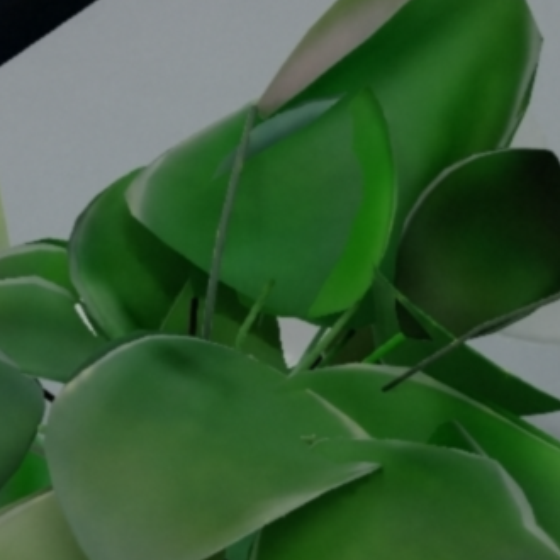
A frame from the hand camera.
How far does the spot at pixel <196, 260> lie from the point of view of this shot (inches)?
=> roughly 5.4 in
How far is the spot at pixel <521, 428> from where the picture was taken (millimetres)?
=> roughly 120 mm
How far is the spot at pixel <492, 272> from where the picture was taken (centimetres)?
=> roughly 12.5 cm
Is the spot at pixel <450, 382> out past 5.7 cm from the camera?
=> yes
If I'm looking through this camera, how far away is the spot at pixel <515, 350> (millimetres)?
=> roughly 245 mm
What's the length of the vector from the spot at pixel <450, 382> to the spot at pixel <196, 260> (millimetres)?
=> roughly 36 mm
